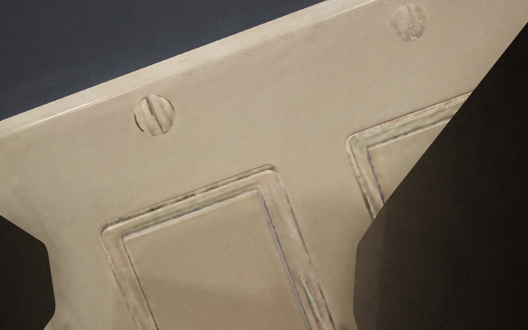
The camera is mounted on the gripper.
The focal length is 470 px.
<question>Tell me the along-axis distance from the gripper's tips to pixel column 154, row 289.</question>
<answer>0.9 centimetres</answer>
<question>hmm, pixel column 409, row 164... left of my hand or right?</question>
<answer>right</answer>
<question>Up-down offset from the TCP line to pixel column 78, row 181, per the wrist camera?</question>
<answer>up: 1.0 centimetres</answer>
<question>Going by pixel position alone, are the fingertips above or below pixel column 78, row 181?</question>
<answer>below</answer>
